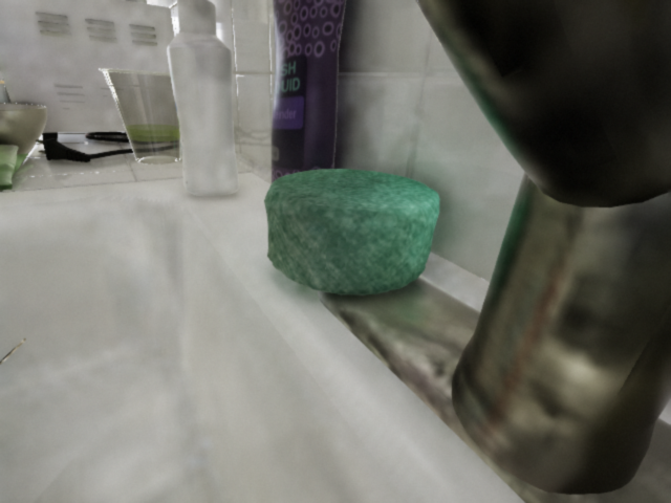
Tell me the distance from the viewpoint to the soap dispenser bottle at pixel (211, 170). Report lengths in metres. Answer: 0.33
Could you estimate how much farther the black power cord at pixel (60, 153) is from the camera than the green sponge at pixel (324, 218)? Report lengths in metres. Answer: 0.27
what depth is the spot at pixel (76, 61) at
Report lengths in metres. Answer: 0.48
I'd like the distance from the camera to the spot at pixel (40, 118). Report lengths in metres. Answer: 0.42
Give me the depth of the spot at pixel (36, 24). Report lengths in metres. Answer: 0.45
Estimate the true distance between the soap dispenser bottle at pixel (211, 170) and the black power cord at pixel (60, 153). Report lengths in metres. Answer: 0.25
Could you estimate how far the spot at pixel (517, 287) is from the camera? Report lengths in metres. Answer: 0.09
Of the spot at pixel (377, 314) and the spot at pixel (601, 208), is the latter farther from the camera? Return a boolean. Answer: False
